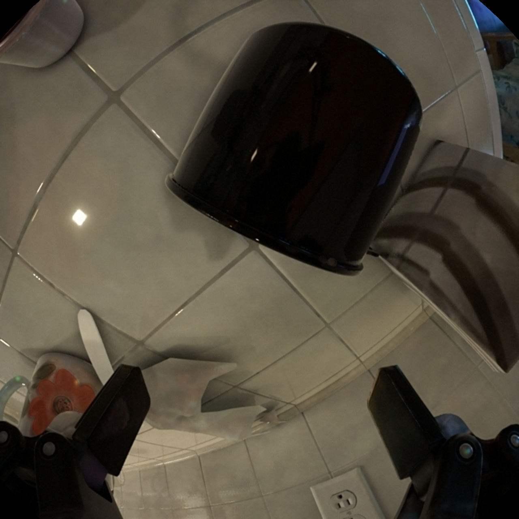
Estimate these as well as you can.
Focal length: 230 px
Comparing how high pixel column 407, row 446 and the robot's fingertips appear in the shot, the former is lower.
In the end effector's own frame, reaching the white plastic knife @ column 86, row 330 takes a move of 11.7 cm left, 1.2 cm down and 3.6 cm forward.
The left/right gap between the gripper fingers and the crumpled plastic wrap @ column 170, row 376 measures 6.9 cm left.
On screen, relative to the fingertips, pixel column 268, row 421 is lower.
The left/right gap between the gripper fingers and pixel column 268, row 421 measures 1.3 cm right.
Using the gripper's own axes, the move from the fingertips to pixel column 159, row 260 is 5.5 cm left, 3.4 cm up and 4.7 cm forward.
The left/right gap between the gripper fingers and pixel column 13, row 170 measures 13.1 cm left.
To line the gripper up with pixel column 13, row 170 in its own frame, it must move 9.4 cm up.
